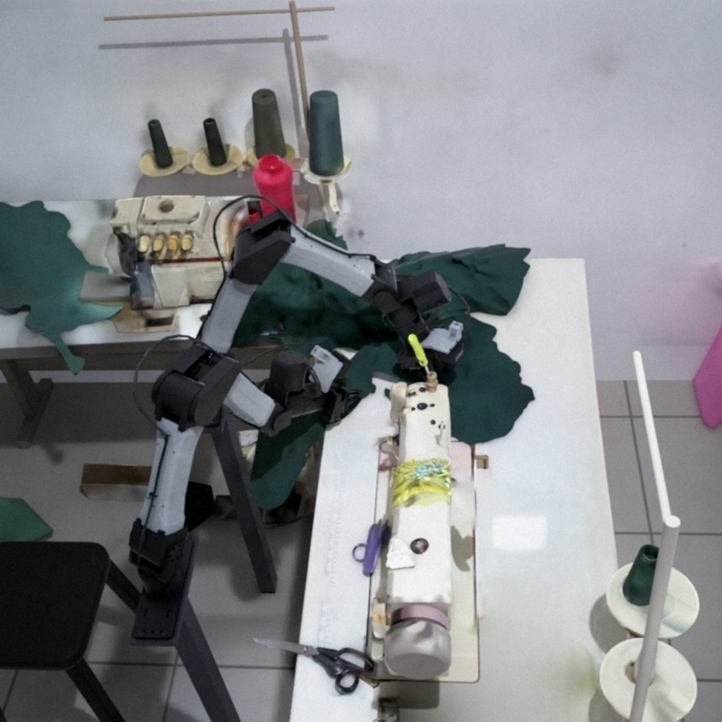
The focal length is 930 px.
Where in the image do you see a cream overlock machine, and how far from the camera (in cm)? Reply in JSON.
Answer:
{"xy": [173, 239], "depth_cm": 202.3}

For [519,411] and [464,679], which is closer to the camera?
[464,679]

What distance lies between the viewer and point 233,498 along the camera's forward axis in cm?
219.3

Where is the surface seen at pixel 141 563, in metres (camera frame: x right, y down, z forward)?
(-0.371, 0.341, 1.576)

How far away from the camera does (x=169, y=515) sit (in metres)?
1.520

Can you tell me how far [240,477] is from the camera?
2.131m

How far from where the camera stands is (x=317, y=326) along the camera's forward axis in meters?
2.025

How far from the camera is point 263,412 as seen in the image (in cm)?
165.5

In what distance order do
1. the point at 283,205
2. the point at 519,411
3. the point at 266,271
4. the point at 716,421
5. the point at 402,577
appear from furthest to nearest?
the point at 716,421
the point at 283,205
the point at 519,411
the point at 266,271
the point at 402,577

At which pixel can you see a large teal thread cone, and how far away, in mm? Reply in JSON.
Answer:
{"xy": [328, 160], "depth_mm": 2159}

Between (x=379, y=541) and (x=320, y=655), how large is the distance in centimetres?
23.1

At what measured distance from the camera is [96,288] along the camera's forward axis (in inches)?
85.02

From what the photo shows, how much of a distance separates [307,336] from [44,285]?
0.655 metres

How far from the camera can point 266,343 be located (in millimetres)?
2089

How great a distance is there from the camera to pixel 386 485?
5.785ft

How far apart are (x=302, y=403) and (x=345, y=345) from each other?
27.8cm

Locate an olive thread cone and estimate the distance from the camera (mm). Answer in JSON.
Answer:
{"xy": [261, 99], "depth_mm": 2121}

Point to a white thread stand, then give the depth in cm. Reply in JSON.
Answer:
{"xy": [677, 682], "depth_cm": 130.6}

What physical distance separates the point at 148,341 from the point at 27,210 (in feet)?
1.976

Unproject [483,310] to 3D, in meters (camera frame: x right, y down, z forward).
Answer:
(0.270, -0.111, 2.057)

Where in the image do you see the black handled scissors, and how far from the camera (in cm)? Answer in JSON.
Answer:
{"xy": [309, 649], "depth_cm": 153.7}

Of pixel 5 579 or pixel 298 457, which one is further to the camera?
pixel 5 579
